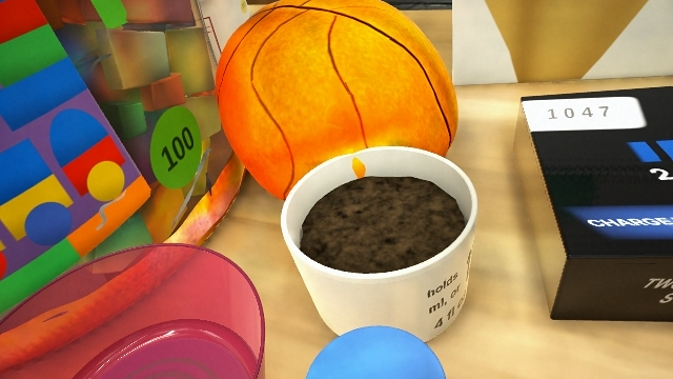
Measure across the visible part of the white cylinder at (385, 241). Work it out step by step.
True span ≈ 7.6 cm
Endpoints: (283, 234), (473, 248)
Apparent span = √((473 - 283)² + (248 - 234)²) = 191 px
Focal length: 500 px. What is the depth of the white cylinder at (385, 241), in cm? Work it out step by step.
Distance = focal length · true span / apparent span = 500 · 7.6 / 191 = 19.9 cm
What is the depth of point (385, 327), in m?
0.14
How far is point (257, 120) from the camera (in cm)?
24.9
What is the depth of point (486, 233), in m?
0.26
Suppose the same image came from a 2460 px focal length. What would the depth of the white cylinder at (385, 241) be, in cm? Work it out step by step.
Distance = focal length · true span / apparent span = 2460 · 7.6 / 191 = 97.9 cm
